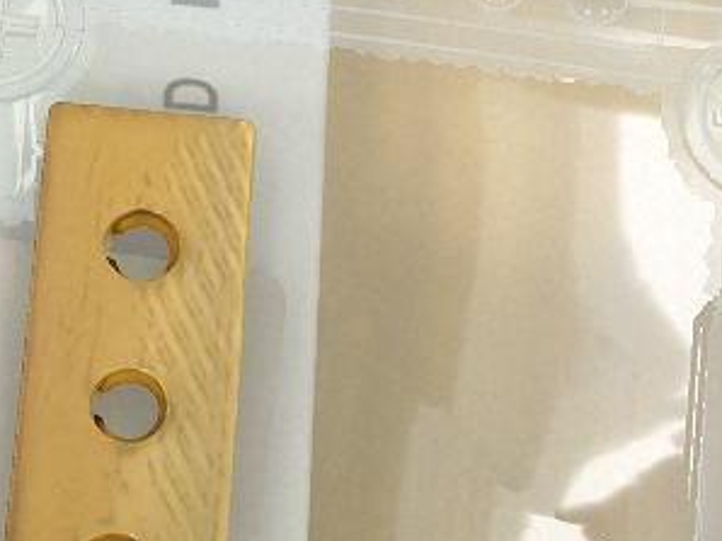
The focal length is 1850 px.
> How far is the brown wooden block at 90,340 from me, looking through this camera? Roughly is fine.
Approximately 34 cm.
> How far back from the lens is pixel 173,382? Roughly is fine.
Approximately 34 cm.
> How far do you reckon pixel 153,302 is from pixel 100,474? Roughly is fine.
They're about 3 cm apart.
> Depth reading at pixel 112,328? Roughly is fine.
About 34 cm from the camera.
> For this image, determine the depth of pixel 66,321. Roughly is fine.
34 cm.
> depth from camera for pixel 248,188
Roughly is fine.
Estimated at 35 cm.
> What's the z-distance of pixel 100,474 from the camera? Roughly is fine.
Roughly 33 cm.
